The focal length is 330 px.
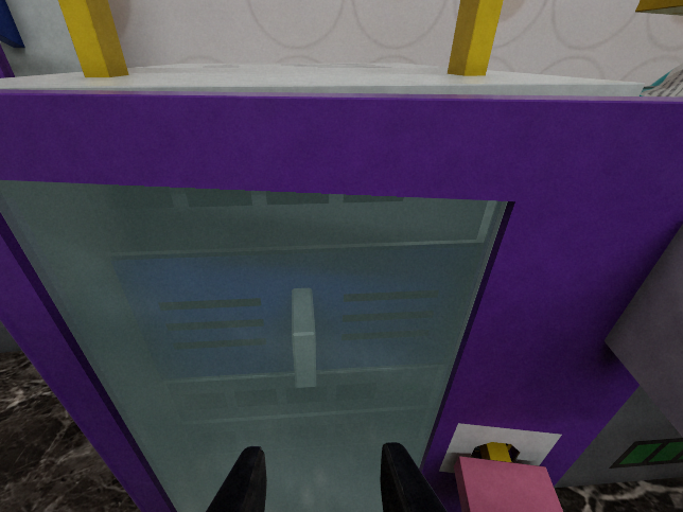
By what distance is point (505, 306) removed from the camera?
3.20 inches

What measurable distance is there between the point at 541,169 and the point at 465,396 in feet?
0.226

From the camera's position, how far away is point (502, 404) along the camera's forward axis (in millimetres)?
100

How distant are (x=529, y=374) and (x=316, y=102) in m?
0.089

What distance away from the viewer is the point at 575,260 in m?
0.074

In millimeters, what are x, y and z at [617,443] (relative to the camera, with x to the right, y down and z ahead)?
(169, 119, 206)

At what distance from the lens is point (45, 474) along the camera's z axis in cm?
21.5

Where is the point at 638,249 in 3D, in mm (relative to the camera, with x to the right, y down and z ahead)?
(61, 0, 72)

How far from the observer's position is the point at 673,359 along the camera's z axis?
67mm

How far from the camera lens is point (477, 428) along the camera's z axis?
107 mm

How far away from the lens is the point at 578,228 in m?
0.070

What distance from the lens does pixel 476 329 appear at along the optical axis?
0.086 meters

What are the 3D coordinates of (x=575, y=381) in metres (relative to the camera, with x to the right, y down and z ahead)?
(0.064, 0.036, 0.092)

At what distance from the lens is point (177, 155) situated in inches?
2.65

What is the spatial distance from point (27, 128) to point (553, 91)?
12.7cm
